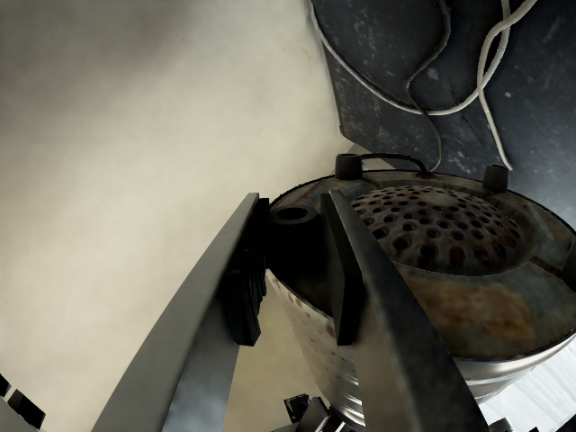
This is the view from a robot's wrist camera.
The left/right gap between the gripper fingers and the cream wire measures 160 mm to the right.
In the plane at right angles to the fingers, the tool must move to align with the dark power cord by 72 mm to the right and 10 mm up.
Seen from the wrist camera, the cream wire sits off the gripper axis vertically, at 64 mm up.
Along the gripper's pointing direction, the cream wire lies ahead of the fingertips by 99 mm.
